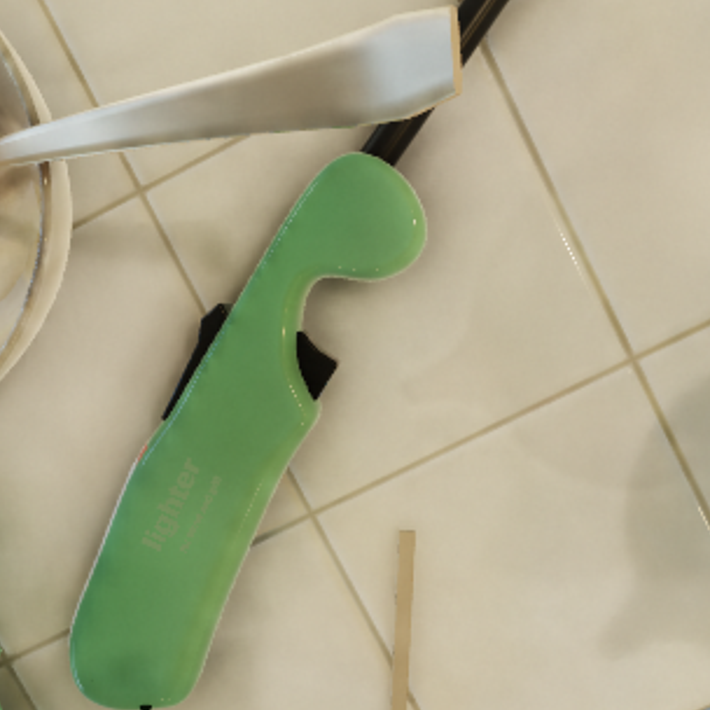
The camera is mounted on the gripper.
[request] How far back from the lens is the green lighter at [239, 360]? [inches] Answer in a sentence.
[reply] Measured from the camera, the green lighter at [239, 360] is 7.6 inches away.
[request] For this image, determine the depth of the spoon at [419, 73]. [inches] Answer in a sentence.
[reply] The depth of the spoon at [419, 73] is 4.0 inches.
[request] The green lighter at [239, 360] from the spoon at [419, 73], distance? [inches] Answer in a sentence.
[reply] The estimated distance from the spoon at [419, 73] to the green lighter at [239, 360] is 4.3 inches.
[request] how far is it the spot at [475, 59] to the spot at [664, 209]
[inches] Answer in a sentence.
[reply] From the spot at [475, 59] to the spot at [664, 209] it is 2.8 inches.
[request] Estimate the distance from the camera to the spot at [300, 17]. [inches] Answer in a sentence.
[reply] The spot at [300, 17] appears at a camera distance of 8.0 inches.
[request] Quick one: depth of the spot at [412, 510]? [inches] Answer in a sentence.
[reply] Measured from the camera, the spot at [412, 510] is 8.5 inches away.
